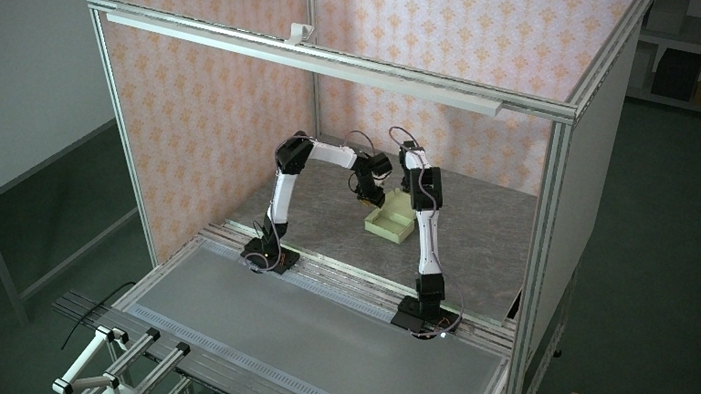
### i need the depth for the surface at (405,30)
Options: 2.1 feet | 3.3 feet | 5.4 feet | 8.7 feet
8.7 feet

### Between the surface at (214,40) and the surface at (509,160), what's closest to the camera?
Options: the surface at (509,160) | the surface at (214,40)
the surface at (214,40)

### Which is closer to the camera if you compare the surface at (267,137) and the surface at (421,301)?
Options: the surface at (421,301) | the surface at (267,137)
the surface at (421,301)

